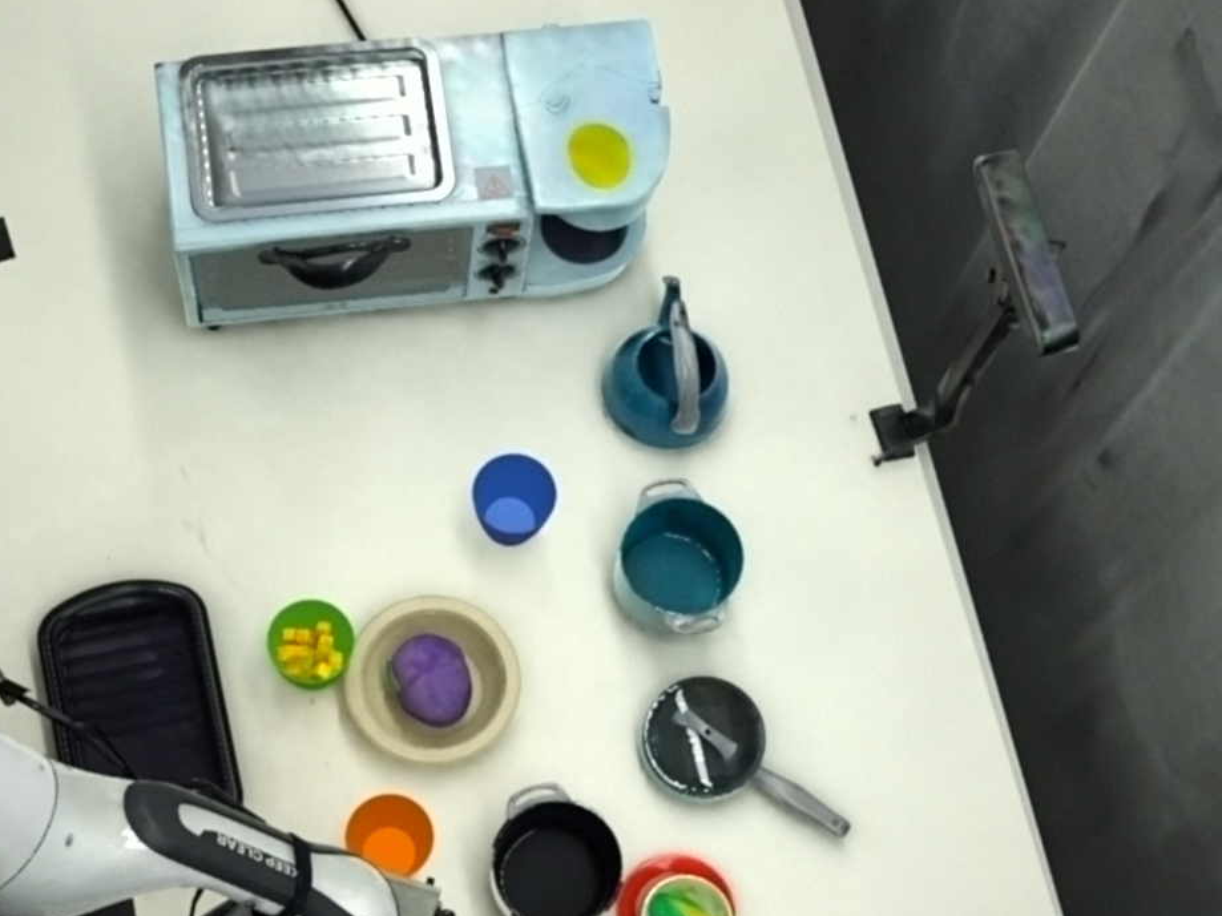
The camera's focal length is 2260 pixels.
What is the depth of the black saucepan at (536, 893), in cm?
200.3
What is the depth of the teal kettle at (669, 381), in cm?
213.6
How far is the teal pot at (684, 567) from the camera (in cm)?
209.9
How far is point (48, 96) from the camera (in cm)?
221.1
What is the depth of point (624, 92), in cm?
202.3
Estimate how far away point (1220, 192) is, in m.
1.908
